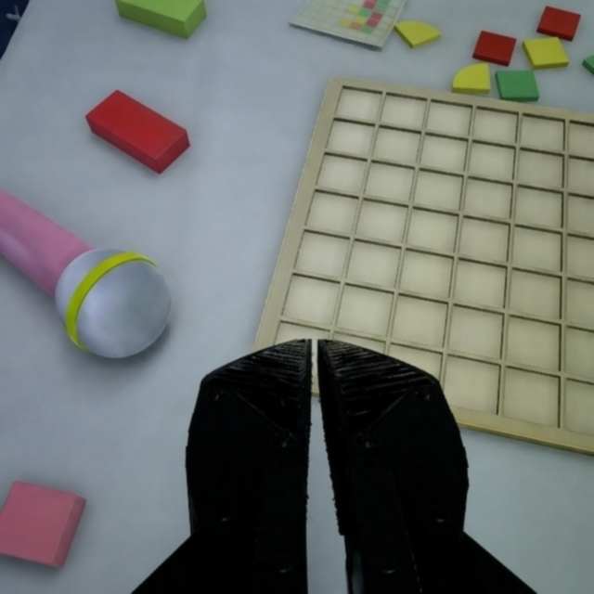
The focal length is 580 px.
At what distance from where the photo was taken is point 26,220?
0.300 metres

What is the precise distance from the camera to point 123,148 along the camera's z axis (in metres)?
0.360

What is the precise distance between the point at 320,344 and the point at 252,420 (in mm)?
54

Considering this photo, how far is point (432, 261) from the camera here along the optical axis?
1.056 ft

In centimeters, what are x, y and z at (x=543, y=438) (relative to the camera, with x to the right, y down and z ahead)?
(11.6, 6.7, 27.3)

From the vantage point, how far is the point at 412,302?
12.21 inches

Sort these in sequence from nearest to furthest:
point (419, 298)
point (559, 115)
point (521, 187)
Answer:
point (419, 298) < point (521, 187) < point (559, 115)

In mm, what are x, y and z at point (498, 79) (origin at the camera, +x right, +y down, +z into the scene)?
(134, -144, 386)

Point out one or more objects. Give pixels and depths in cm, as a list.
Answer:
- pink toy microphone [119,304]: 26.1 cm
- red block [152,142]: 35.0 cm
- pink block [50,515]: 25.2 cm

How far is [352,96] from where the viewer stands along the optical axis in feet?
1.246

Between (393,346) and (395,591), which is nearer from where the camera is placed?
(395,591)

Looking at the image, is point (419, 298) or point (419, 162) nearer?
point (419, 298)

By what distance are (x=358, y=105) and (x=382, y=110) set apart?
0.053 feet

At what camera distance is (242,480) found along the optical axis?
0.107 meters

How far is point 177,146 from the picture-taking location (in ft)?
1.165

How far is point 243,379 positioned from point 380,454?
45 mm

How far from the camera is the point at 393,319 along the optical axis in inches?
11.90

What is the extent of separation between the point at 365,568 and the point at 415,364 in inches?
8.36
